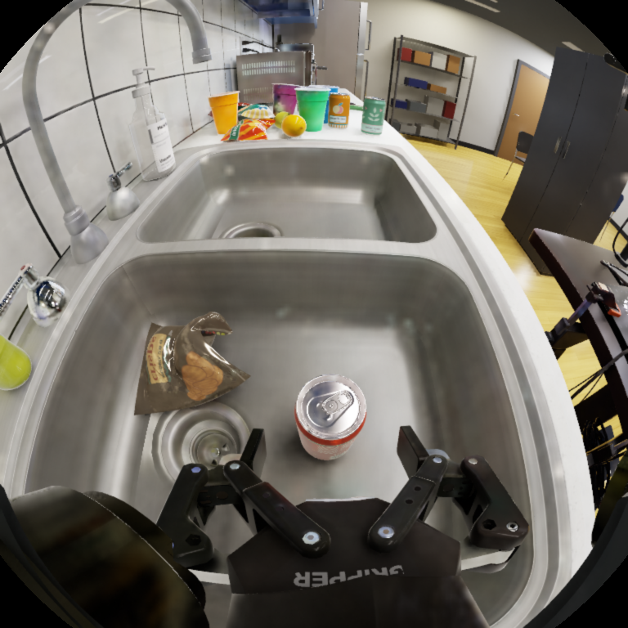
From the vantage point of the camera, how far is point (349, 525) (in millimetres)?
81

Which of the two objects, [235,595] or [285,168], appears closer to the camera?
[235,595]

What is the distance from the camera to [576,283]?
284 millimetres

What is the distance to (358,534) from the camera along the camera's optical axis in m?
0.076

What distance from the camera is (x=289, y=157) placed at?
536 mm

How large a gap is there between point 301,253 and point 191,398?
0.208 m

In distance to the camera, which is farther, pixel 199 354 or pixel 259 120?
pixel 259 120

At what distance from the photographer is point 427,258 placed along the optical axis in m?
0.282

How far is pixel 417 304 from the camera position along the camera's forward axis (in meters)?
0.330

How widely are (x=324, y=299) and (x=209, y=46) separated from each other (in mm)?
1024

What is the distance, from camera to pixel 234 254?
0.935 feet

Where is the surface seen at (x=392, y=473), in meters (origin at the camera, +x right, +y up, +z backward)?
(0.084, -0.170, -0.250)

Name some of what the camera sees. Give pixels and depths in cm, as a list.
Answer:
- brown snack bag (183, 360): 26.3 cm
- red soda can (336, 407): 19.8 cm
- faucet spout (56, 172): 18.1 cm
- faucet handle (31, 278): 17.3 cm
- red snack bag (258, 131): 54.2 cm
- green soda can (370, 103): 52.8 cm

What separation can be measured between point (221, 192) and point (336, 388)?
56.2 cm

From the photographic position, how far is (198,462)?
290 mm

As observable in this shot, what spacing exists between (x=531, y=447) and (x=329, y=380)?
0.593 ft

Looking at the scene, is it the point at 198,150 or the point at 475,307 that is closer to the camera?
the point at 475,307

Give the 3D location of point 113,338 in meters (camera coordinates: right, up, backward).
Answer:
(-0.247, -0.031, -0.272)
